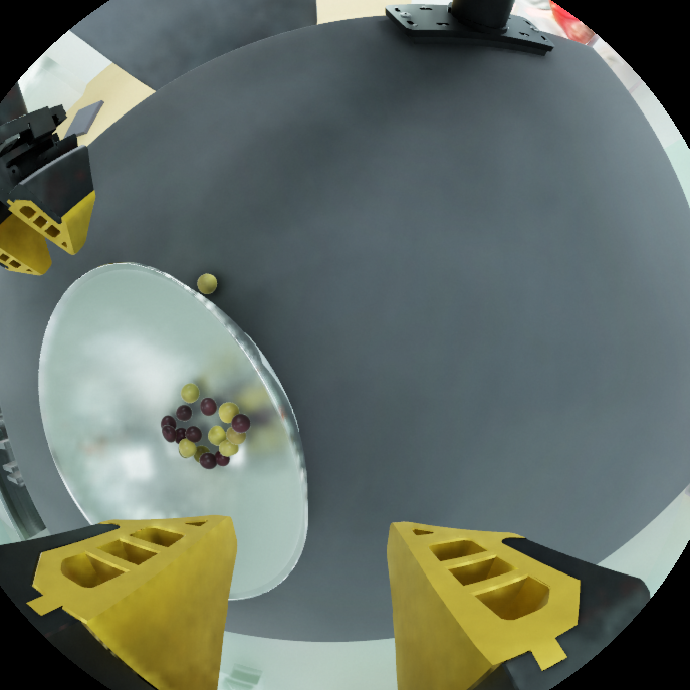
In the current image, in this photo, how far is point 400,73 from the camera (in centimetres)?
16.7

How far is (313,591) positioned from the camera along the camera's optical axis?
0.206m

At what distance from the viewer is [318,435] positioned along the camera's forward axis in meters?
0.193

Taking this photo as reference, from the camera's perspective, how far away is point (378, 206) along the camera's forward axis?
179 millimetres

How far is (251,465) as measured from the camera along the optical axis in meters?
0.188

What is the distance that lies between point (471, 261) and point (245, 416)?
19.1 cm

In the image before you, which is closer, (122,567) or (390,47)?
(122,567)

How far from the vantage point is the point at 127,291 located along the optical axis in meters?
0.133

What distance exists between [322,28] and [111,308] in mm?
350

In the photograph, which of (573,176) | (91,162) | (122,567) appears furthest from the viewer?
(91,162)

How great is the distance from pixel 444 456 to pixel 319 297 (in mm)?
145

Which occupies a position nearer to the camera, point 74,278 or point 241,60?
point 241,60

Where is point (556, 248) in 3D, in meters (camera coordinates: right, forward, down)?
(0.168, 0.170, -0.075)

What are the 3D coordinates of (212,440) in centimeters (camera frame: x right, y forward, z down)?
(-9.8, 18.5, 7.1)

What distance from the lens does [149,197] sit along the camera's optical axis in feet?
0.630

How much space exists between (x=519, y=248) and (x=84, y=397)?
35.4cm

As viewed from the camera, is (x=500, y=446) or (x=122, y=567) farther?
(x=500, y=446)

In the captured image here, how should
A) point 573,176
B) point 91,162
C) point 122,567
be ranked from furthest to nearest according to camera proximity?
point 91,162 → point 573,176 → point 122,567

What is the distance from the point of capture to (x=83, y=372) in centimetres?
14.9

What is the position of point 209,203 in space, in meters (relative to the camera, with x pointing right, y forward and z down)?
(-0.107, 0.188, -0.114)

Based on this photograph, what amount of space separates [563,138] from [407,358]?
267mm

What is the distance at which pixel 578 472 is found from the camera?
0.179 meters

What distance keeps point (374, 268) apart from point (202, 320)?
0.116 meters
